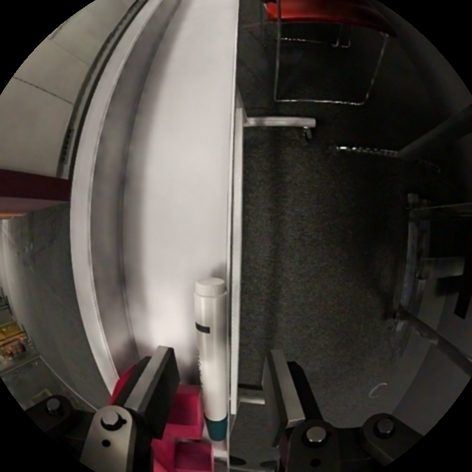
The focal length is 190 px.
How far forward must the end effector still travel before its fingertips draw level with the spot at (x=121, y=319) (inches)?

Approx. 1.0 in.

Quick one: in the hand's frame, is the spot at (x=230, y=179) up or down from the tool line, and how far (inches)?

The gripper should go 3.3 in up.

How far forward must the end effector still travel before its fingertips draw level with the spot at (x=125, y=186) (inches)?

Approx. 1.3 in.

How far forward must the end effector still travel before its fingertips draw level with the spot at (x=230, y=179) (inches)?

Approx. 0.6 in.

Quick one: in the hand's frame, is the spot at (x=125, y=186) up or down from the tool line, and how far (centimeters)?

Shift 8.9 cm up.

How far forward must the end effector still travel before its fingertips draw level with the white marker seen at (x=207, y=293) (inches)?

Approx. 0.3 in.

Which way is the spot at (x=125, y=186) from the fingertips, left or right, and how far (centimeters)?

Roughly 6.1 cm left.

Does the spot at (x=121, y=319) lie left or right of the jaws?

For the spot at (x=121, y=319), it's left.

